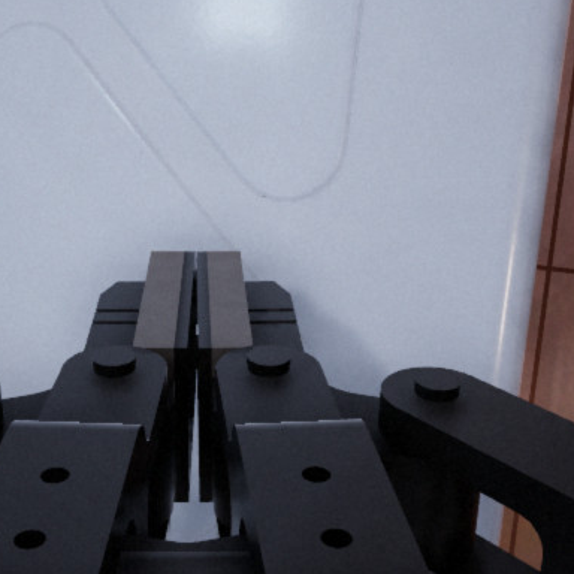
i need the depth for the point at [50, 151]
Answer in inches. Approximately 7.3 in.
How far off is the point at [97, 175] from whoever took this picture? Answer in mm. About 185 mm.
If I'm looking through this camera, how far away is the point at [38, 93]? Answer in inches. About 7.3 in from the camera.
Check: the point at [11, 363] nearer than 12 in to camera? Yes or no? Yes.
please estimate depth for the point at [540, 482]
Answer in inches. It's 3.8 in away.
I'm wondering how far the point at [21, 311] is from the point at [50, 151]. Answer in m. 0.030 m or so.
